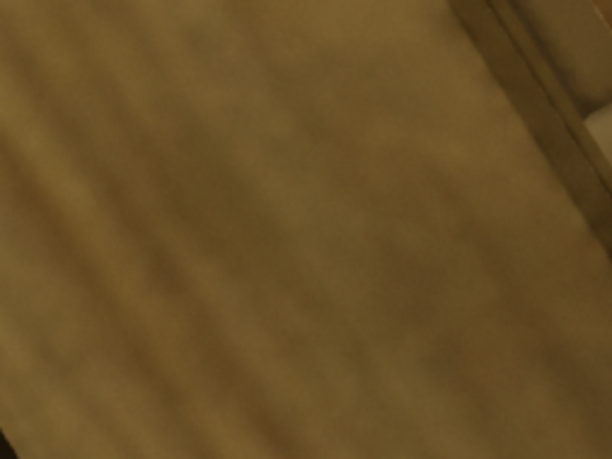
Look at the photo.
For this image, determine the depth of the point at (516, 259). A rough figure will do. Around 4 inches.
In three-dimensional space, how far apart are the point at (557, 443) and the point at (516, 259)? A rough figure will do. Around 1 inch.
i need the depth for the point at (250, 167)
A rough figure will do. Around 4 inches.
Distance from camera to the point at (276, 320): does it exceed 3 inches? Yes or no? Yes.
